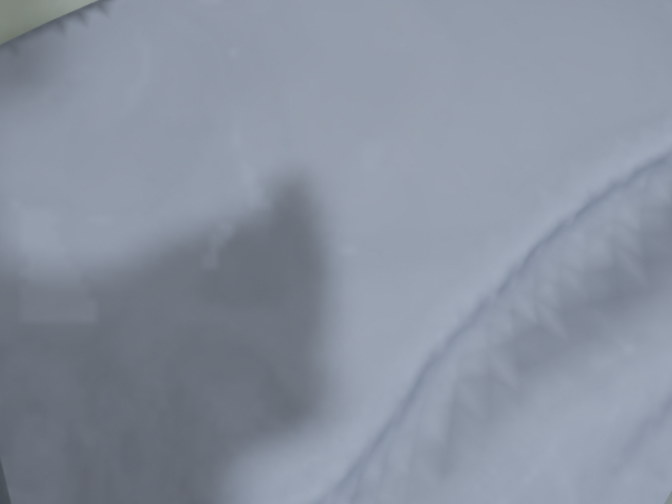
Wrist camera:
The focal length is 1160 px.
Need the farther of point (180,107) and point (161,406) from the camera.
Point (180,107).

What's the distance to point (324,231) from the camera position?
0.339 m.

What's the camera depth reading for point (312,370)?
0.314 m.

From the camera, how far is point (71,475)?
0.303 m.

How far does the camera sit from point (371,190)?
0.346 m.

